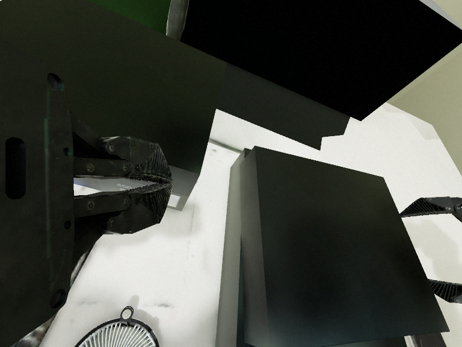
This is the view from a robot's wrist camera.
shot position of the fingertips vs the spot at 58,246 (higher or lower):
higher
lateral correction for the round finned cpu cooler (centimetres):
4.9 to the left
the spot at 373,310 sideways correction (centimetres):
22.2 to the right
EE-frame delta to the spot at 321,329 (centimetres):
15.3 to the right, then 14.9 down, then 3.3 forward
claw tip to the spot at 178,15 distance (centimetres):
43.6
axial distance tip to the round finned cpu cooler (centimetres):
1.2
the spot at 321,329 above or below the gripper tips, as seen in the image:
below
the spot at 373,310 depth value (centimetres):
24.1
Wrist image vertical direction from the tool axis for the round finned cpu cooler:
down
